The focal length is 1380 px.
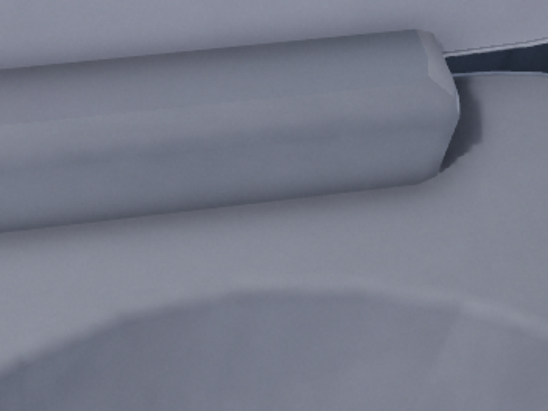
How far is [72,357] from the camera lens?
259mm

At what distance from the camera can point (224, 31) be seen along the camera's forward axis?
26.2cm

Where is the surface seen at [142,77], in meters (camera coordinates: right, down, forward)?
(-0.025, -0.024, 0.259)

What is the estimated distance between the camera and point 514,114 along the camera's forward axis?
30.2cm

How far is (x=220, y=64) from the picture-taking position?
0.264m

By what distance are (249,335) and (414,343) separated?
0.109 feet

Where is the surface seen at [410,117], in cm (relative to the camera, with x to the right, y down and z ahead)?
(2.6, -1.7, 26.8)

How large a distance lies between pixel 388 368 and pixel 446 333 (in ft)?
0.058

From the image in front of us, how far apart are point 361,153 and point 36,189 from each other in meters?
0.064

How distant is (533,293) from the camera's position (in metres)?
0.275

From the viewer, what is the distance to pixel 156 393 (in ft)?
0.938

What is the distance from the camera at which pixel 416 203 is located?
11.17 inches

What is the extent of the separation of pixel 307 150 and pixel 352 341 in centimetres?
4.3

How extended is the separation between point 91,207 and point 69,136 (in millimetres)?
20

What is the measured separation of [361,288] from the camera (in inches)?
10.70

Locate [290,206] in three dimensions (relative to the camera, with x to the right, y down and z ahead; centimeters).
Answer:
(0.3, 0.0, 27.8)

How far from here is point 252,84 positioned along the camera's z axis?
26.2 cm
